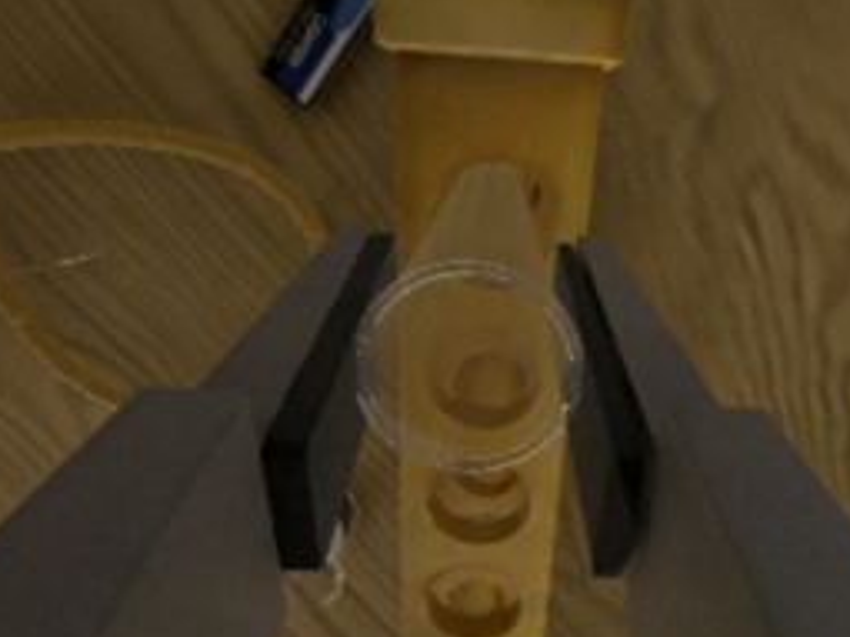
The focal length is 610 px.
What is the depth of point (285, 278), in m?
0.271
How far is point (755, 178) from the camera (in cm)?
26.0
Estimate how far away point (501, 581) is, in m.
0.267
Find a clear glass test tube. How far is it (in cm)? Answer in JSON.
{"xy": [435, 378], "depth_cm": 7.4}
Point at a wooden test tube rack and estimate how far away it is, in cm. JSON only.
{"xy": [461, 575], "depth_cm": 26.5}
